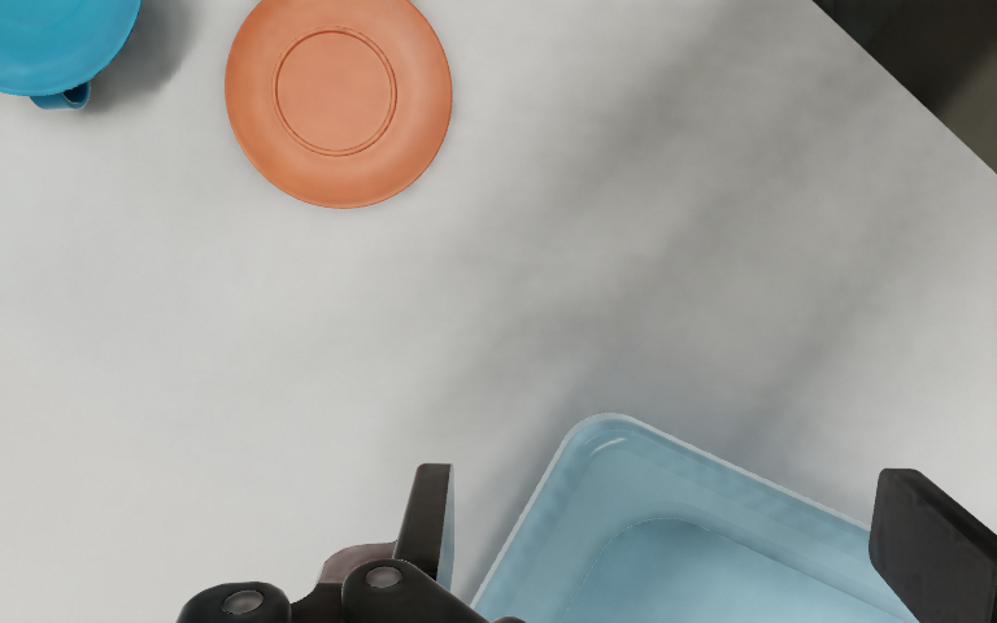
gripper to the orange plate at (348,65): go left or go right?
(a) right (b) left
(b)
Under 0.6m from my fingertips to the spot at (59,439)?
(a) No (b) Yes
(b)
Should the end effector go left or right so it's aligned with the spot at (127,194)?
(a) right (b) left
(b)
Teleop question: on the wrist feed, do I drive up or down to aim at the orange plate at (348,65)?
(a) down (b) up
(b)
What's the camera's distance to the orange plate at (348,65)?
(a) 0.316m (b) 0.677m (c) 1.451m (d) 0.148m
(a)
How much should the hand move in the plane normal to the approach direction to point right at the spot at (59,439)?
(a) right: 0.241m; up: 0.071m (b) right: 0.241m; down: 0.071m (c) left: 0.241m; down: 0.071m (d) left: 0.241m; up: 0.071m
(c)
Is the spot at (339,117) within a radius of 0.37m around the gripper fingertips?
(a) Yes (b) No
(a)
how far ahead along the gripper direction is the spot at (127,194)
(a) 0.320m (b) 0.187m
(b)
